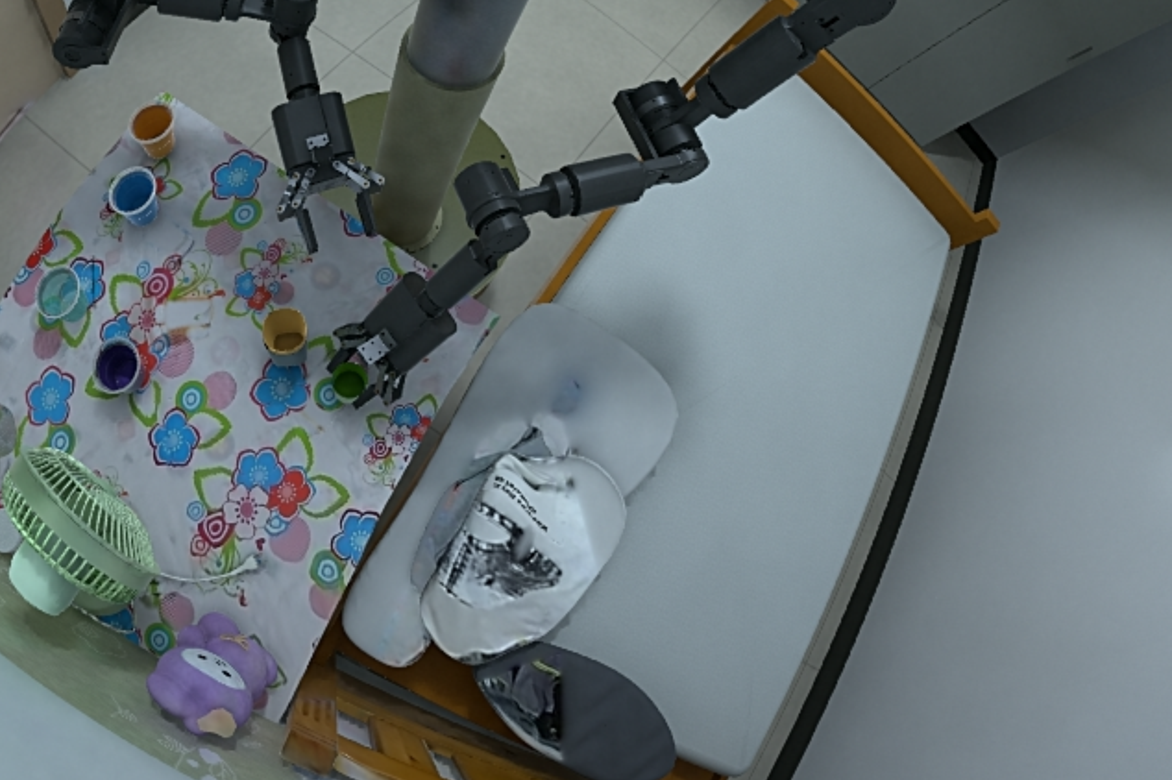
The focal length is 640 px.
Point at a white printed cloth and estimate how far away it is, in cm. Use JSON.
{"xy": [505, 588], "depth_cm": 107.2}
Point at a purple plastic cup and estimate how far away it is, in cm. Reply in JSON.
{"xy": [121, 353], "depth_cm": 71.5}
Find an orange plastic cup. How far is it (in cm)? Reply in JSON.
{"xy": [146, 126], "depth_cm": 74.1}
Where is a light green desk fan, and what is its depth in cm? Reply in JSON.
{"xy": [60, 549], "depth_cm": 48.4}
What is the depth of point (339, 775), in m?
0.745
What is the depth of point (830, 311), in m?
1.613
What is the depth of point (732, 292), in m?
1.475
